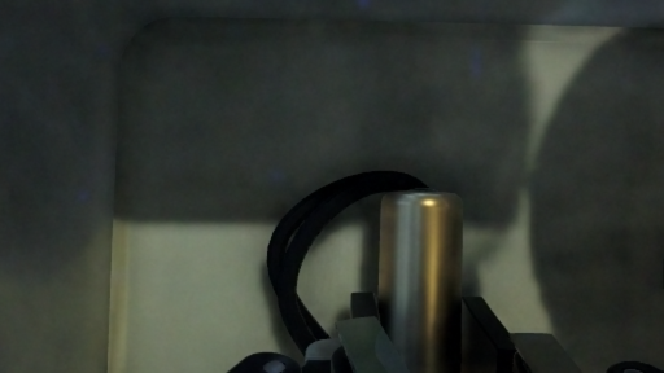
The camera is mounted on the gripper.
What distance separates point (154, 60) from the camera (millimetres)?
Answer: Approx. 181 millimeters.
Give me the depth of the small torch at (420, 330). (Unit: millimetres)
Answer: Approx. 147 millimeters.
what is distance of point (392, 284) to the camera
(Unit: millimetres)
Answer: Approx. 152 millimeters.
What's the front-to-back distance from point (545, 358) to point (170, 156), relative to the camera (millimetres)?
Answer: Approx. 72 millimeters.
Depth reading at point (358, 231) (millimetres)?
Answer: Approx. 181 millimeters.
Estimate the real-world distance between point (170, 156) and the small torch at (420, 330). (Unit: millimetres)
Answer: Approx. 100 millimeters.
